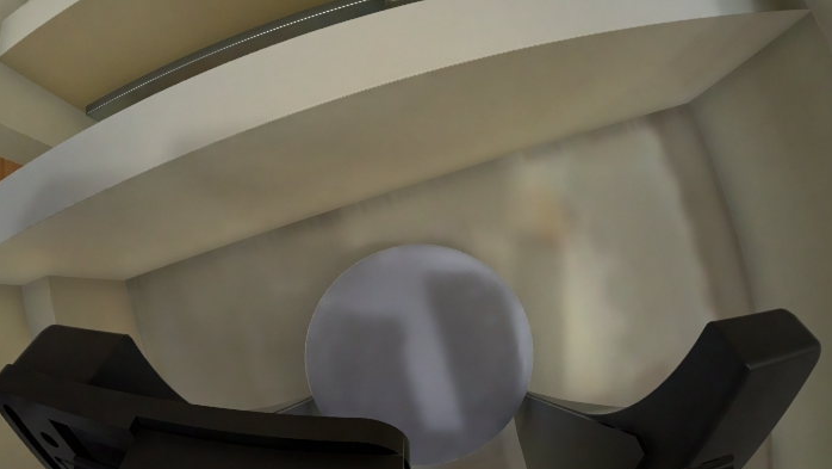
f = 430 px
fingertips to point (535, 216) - 8.8 centimetres.
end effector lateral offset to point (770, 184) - 15.3 centimetres to the right.
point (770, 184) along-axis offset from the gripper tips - 2.6 centimetres.
